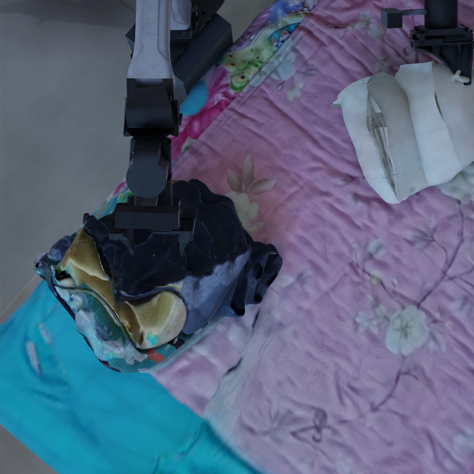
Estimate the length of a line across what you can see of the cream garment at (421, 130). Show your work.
Real size ~ 21.1 cm
Opposite edges: (396, 73), (444, 182)
Apparent size = sqrt((444 - 396)**2 + (182 - 73)**2) = 119 px
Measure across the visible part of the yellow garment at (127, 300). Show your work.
Real size ~ 23.2 cm
Opposite edges: (64, 253), (176, 336)
Apparent size = sqrt((176 - 64)**2 + (336 - 253)**2) = 139 px
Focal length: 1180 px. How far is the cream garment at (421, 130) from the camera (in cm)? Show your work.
Distance from the camera = focal length * real size / apparent size = 1180 * 21.1 / 119 = 209.2 cm
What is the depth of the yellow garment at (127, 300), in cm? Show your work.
Distance from the camera = focal length * real size / apparent size = 1180 * 23.2 / 139 = 196.9 cm
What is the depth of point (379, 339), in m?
2.114
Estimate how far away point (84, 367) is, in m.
2.118
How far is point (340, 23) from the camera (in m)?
2.185
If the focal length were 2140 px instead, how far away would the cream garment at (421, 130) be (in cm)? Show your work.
Distance from the camera = focal length * real size / apparent size = 2140 * 21.1 / 119 = 379.4 cm
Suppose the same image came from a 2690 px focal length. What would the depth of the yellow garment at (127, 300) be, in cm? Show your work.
Distance from the camera = focal length * real size / apparent size = 2690 * 23.2 / 139 = 449.0 cm
